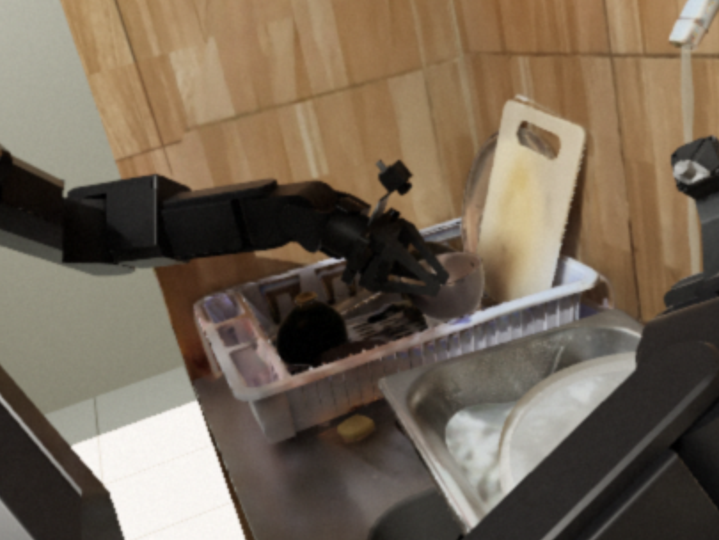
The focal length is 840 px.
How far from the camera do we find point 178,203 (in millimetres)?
1025

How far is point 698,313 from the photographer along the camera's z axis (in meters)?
0.405

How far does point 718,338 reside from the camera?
38.0 cm

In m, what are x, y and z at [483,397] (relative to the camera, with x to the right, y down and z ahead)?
(0.134, 0.137, 0.903)

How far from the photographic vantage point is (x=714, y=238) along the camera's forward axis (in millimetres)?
482

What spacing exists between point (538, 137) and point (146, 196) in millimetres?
549

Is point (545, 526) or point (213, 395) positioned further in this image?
point (213, 395)

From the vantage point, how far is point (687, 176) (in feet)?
1.534

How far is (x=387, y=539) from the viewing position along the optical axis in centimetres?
88.0

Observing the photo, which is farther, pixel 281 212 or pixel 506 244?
pixel 506 244

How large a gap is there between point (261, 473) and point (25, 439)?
0.693 meters

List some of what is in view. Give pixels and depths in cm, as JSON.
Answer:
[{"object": "cream cutting board", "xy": [531, 260], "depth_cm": 118.8}, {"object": "dark rounded container", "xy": [329, 327], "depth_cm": 122.1}]

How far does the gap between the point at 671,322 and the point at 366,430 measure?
0.669 meters

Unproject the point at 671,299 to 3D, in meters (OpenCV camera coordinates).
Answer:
(0.185, 0.018, 0.506)

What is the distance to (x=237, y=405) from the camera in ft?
3.959

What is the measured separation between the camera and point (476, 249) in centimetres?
132.9

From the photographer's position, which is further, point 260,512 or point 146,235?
point 146,235

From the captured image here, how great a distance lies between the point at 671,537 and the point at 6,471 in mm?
269
